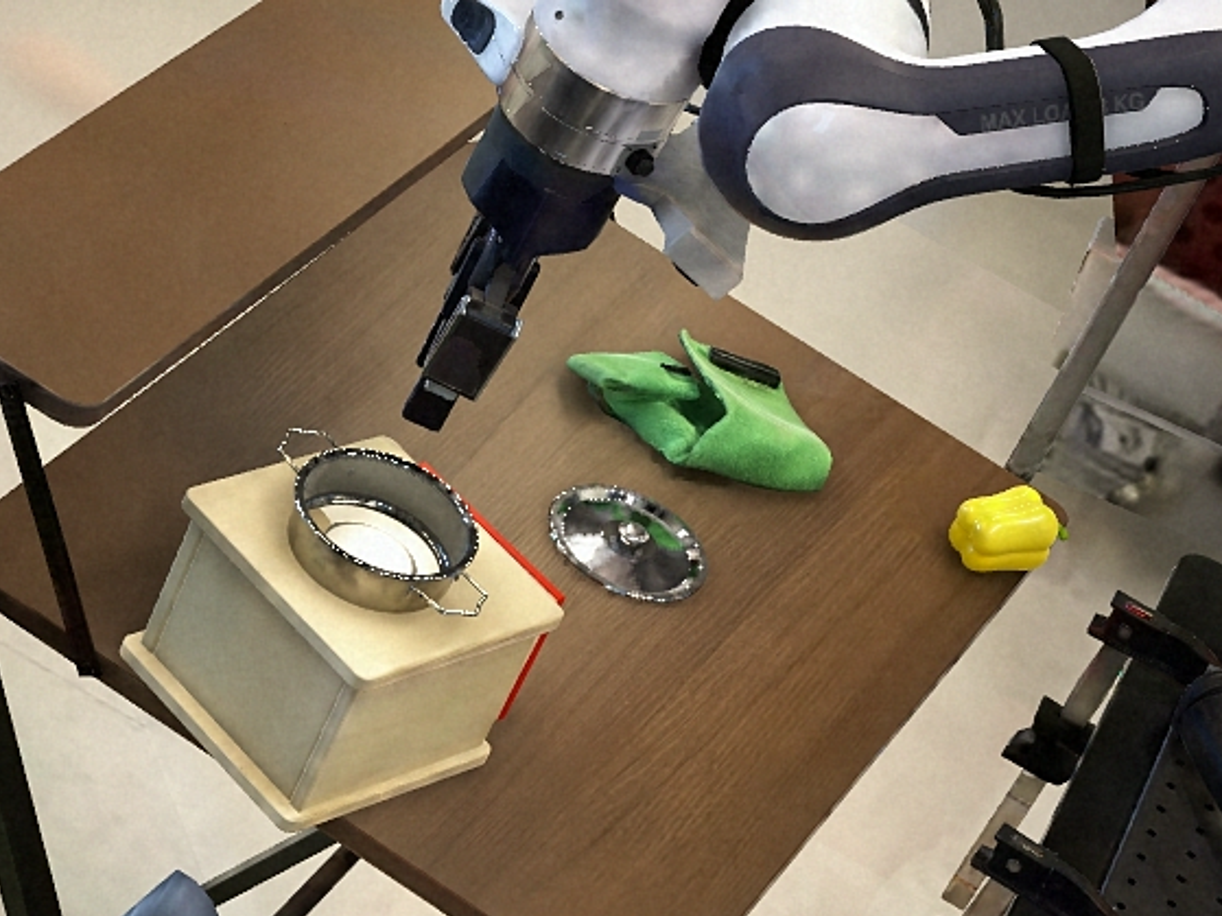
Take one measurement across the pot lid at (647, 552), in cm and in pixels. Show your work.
Real size ≈ 9.9 cm
Endpoints: (551, 504), (704, 581)
Apparent size = √((704 - 551)² + (581 - 504)²) = 171 px
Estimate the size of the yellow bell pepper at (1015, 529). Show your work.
Real size ≈ 6.3 cm
Endpoints: (955, 546), (1057, 519)
Apparent size = √((1057 - 955)² + (546 - 519)²) = 106 px
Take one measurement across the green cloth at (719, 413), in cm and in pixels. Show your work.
Real size ≈ 16.4 cm
Endpoints: (579, 354), (830, 461)
Apparent size = √((830 - 579)² + (461 - 354)²) = 273 px
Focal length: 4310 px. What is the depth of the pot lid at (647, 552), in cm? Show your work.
Depth = focal length · real size / apparent size = 4310 · 9.9 / 171 = 249.5 cm
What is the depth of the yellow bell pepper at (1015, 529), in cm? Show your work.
Depth = focal length · real size / apparent size = 4310 · 6.3 / 106 = 256.2 cm
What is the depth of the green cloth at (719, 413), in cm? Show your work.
Depth = focal length · real size / apparent size = 4310 · 16.4 / 273 = 258.9 cm
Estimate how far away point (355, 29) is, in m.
2.549
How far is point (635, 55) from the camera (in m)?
2.029
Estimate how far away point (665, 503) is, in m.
2.526
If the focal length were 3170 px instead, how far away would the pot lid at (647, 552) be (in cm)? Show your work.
Depth = focal length · real size / apparent size = 3170 · 9.9 / 171 = 183.5 cm
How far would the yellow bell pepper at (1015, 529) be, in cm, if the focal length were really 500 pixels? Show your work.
Depth = focal length · real size / apparent size = 500 · 6.3 / 106 = 29.7 cm
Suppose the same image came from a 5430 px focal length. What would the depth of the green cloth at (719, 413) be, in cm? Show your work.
Depth = focal length · real size / apparent size = 5430 · 16.4 / 273 = 326.2 cm
